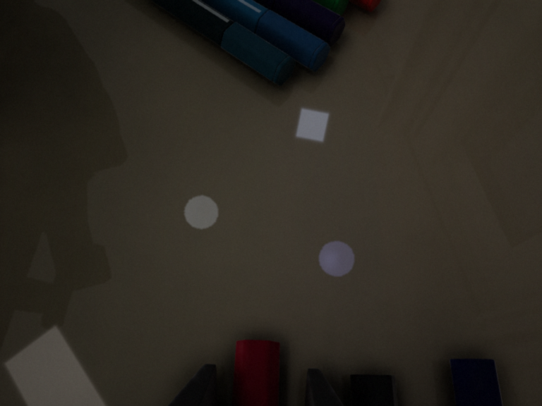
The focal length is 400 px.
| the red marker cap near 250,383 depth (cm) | 9.8 |
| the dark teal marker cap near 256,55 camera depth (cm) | 14.0 |
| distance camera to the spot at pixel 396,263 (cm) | 12.2 |
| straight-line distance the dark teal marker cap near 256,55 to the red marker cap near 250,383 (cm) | 10.4 |
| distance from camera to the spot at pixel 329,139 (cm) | 13.9 |
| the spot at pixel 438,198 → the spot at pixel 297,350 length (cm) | 6.6 |
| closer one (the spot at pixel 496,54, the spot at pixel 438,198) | spot at pixel 438,198 |
